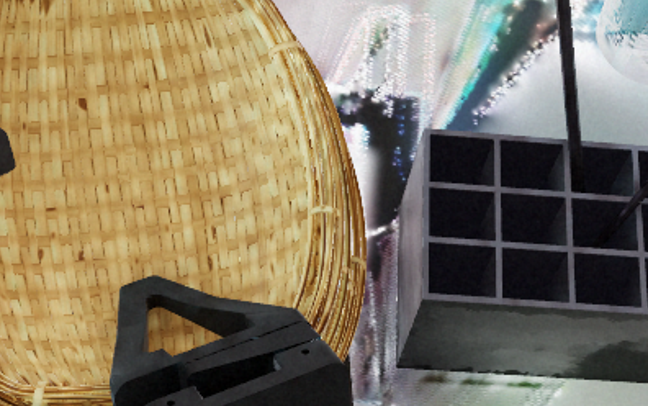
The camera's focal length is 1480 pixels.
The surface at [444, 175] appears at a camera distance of 30 inches.
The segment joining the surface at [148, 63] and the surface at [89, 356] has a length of 5 inches.
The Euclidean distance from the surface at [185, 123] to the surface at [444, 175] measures 9 inches.
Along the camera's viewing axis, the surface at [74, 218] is 22 inches out.
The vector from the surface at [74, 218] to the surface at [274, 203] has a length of 3 inches.
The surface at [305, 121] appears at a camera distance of 22 inches.
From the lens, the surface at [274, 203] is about 22 inches away.
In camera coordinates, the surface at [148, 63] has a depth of 23 inches.
